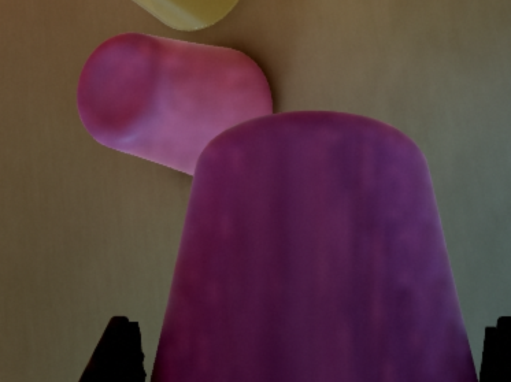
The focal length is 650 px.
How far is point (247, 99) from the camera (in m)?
0.335
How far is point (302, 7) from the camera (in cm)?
35.6
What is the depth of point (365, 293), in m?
0.114
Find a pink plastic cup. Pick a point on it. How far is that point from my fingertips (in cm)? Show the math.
Where the fingertips would meet: at (312, 368), depth ≈ 14.4 cm
Pink plastic cup: at (143, 117), depth ≈ 28.6 cm
Forward = object depth − fingertip depth = 28.6 − 14.4 = 14.2 cm
Right of the fingertips ≈ -7.0 cm
Down from the fingertips ≈ -5.4 cm
Total distance = √(forward² + right² + down²) = √(14.2² + (-7.0)² + (-5.4)²) = 16.7 cm
